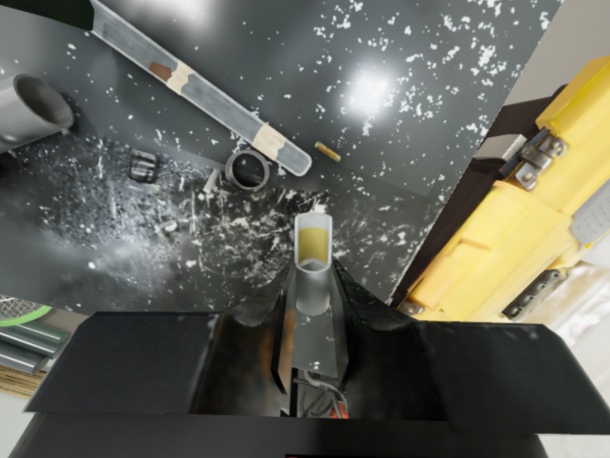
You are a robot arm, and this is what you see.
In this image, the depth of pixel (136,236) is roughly 0.22 m.
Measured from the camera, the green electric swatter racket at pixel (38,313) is 0.52 m away.
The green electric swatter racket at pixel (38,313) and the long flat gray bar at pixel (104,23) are 0.65 m apart.
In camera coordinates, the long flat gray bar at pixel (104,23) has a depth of 0.16 m.
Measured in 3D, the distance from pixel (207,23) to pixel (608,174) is 0.34 m.
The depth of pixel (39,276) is 0.23 m.
